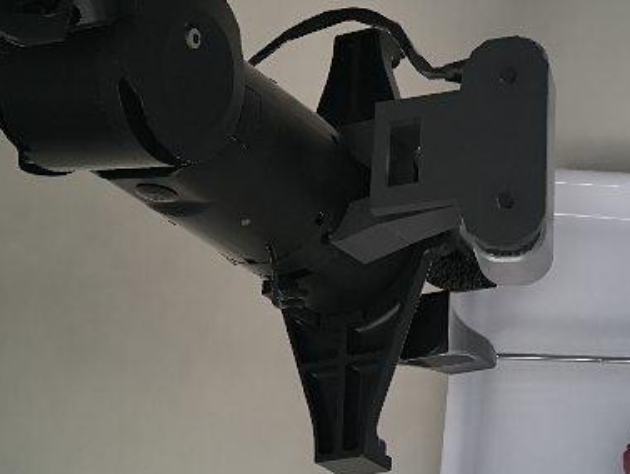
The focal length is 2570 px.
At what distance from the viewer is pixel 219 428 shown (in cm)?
101.3

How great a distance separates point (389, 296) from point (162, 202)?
103 millimetres

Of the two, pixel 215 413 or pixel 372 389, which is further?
pixel 215 413

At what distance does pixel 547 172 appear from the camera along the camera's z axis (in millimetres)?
836

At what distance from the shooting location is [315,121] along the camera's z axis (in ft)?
2.792

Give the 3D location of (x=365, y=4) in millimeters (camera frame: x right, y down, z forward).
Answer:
(21, -98, 1086)

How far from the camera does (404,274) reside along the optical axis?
0.889 m

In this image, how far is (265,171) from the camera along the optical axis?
32.32 inches

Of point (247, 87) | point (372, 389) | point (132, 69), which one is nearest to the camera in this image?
point (132, 69)

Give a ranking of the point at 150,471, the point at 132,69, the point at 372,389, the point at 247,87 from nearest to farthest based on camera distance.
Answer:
the point at 132,69 → the point at 247,87 → the point at 372,389 → the point at 150,471

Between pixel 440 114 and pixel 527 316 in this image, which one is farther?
pixel 527 316

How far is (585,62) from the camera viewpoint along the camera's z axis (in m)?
1.066

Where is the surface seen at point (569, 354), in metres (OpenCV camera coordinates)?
(0.100, 0.046, 1.010)

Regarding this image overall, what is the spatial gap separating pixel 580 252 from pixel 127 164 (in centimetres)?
29.2

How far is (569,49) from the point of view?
1.069 meters

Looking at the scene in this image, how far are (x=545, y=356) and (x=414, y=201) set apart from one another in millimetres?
174

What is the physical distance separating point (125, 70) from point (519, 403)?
303 mm

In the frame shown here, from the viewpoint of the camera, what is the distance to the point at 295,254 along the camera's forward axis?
2.807 ft

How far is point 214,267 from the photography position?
1.041 m

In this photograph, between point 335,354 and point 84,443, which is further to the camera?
point 84,443

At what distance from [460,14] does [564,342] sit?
0.510ft

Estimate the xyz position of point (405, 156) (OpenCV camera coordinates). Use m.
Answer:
(0.031, -0.027, 0.875)

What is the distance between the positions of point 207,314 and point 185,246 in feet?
0.104
